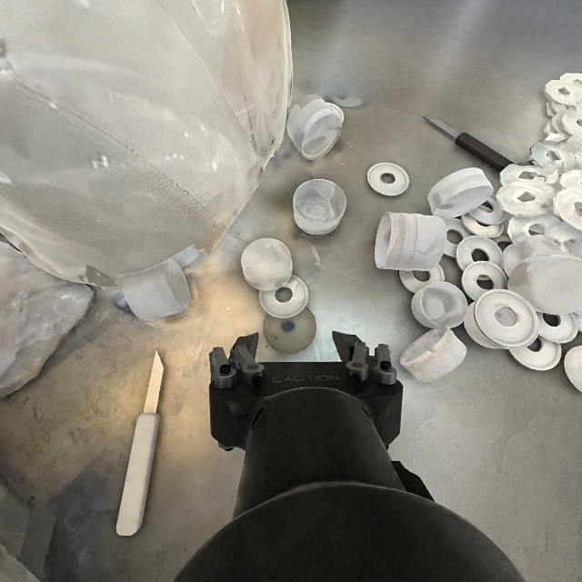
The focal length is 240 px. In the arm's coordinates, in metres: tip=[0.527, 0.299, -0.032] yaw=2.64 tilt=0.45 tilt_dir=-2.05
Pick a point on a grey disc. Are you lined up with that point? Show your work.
Grey disc: at (304, 324)
Going straight down, the gripper lands at: (294, 336)
Offset right in the image ≈ 0.010 m
Offset up in the image ≈ 0.012 m
Image right, in the arm's axes = (cos(yaw), sin(yaw)) = (cos(2.64), sin(2.64)) = (-0.877, 0.481)
Image up, in the arm's axes = (-sin(yaw), cos(yaw)) = (-0.481, -0.877)
Move = offset right · image right + offset up · image up = 0.010 · (-0.877, 0.481) + 0.012 · (-0.481, -0.877) = (-0.015, -0.006) m
New position = tip + move = (0.527, 0.299) + (-0.015, -0.006) = (0.512, 0.293) m
Distance to move = √((-0.015)² + (-0.006)²) = 0.016 m
Lined up (within 0.02 m)? 0.016 < 0.02, so yes
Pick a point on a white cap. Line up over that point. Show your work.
White cap: at (319, 125)
Going straight down, the gripper lands at: (294, 336)
Offset right in the image ≈ 0.041 m
Offset up in the image ≈ 0.288 m
Image right, in the arm's axes = (cos(yaw), sin(yaw)) = (cos(2.64), sin(2.64)) = (-0.877, 0.481)
Image up, in the arm's axes = (-sin(yaw), cos(yaw)) = (-0.481, -0.877)
Move = offset right · image right + offset up · image up = 0.041 · (-0.877, 0.481) + 0.288 · (-0.481, -0.877) = (-0.174, -0.233) m
New position = tip + move = (0.527, 0.299) + (-0.174, -0.233) = (0.353, 0.066) m
Distance to move = √((-0.174)² + (-0.233)²) = 0.291 m
Lined up before the move (within 0.02 m)? 0.291 ≥ 0.02, so no
